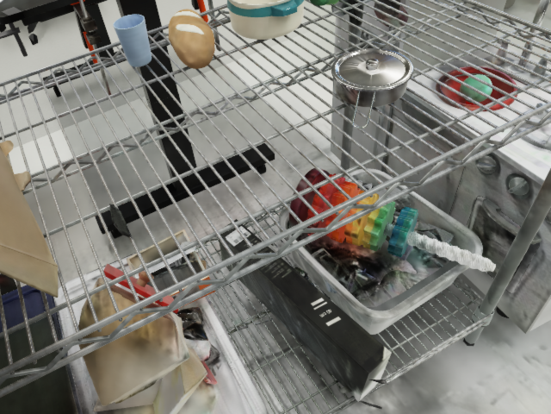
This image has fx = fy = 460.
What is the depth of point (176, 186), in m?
1.43
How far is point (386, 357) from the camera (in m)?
0.83
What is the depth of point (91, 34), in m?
0.93
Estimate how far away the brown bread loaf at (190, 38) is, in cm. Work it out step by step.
Actual span ≈ 6.5 cm
Edges: (174, 48), (210, 28)
Span in pixels = √((210 − 174)² + (48 − 28)²) = 41 px
Depth = focal length × actual span / span in pixels = 460 × 6.5 / 41 = 72.9 cm
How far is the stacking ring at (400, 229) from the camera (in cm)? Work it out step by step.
Actual span ≈ 10.3 cm
Edges: (393, 255), (411, 207)
Span in pixels = √((411 − 393)² + (255 − 207)²) = 51 px
Depth = focal length × actual span / span in pixels = 460 × 10.3 / 51 = 92.9 cm
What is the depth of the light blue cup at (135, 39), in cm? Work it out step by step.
Actual span ≈ 7.9 cm
Edges: (126, 15), (145, 64)
Span in pixels = √((145 − 126)² + (64 − 15)²) = 53 px
Depth = focal length × actual span / span in pixels = 460 × 7.9 / 53 = 68.6 cm
